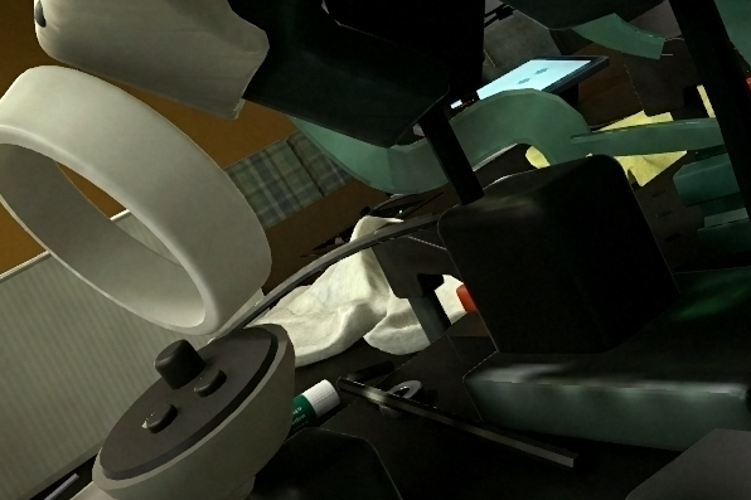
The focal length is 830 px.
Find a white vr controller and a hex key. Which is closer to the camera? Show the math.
White vr controller: pixel (208, 208), depth ≈ 20.2 cm
Hex key: pixel (529, 443), depth ≈ 23.2 cm
Comparison: 20.2 < 23.2
Closer to the camera: white vr controller
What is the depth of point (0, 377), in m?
0.652
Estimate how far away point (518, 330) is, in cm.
24.6
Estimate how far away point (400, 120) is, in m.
0.236
